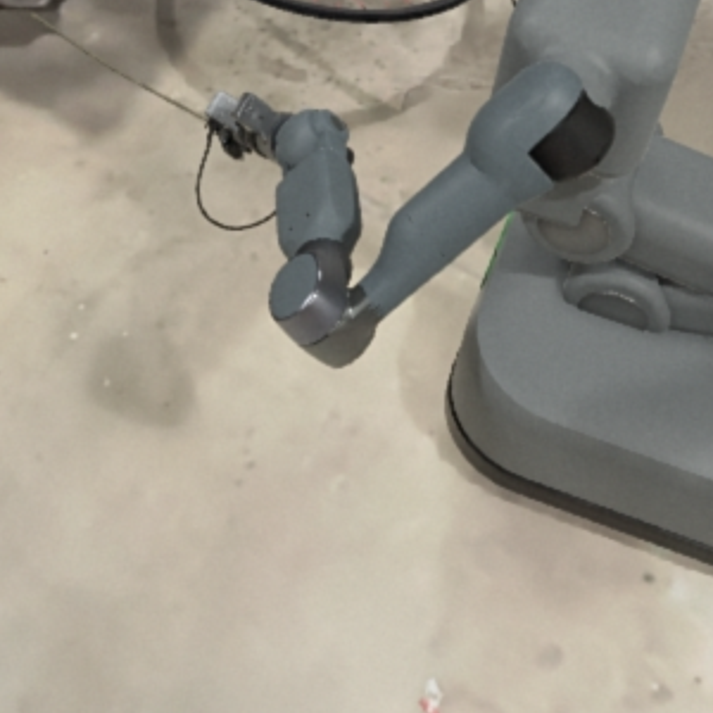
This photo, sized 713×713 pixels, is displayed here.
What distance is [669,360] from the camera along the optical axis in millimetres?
2033

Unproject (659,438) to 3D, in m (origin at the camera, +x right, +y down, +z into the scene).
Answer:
(0.407, 0.110, 1.975)

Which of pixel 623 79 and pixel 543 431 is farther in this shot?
pixel 543 431

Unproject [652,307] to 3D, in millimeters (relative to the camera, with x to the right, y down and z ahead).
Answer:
(405, -67, 2012)

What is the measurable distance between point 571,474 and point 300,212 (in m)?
0.56

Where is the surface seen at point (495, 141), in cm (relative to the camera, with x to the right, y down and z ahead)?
(15.2, -23.5, 159.0)

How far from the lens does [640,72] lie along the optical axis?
162.3cm

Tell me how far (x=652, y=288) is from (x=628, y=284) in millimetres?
33

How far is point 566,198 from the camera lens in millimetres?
1886

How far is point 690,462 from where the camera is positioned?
196.9cm

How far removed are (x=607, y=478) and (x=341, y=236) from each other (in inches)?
21.22

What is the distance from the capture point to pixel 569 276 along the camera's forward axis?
2.06 metres

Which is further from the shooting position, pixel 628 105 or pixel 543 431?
pixel 543 431

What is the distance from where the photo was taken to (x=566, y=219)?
6.297 ft

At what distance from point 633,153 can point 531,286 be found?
15.22 inches

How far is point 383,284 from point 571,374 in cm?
44.5

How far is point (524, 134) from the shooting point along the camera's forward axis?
1581 mm

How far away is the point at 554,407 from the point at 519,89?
0.55 m

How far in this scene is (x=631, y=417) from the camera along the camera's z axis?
78.14 inches

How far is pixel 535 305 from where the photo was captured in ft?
6.78
